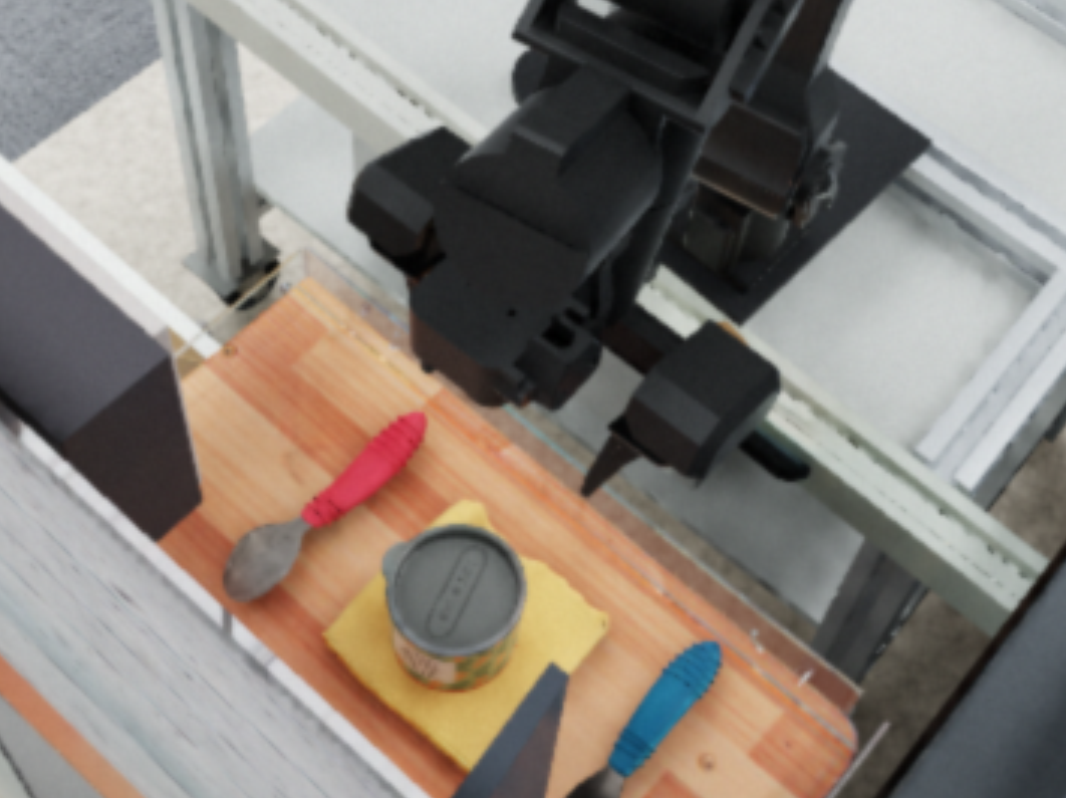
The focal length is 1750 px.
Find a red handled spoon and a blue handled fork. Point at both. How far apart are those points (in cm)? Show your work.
Red handled spoon: at (260, 573), depth ≈ 88.6 cm
Blue handled fork: at (679, 682), depth ≈ 87.9 cm
Offset across the image ≈ 21.8 cm
Depth offset = 88.6 - 87.9 = 0.7 cm
Total distance = sqrt(offset across the image^2 + depth offset^2) = sqrt(21.8^2 + 0.7^2) = 21.8 cm
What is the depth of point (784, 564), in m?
1.305
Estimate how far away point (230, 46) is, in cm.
127.9
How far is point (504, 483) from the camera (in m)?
0.945
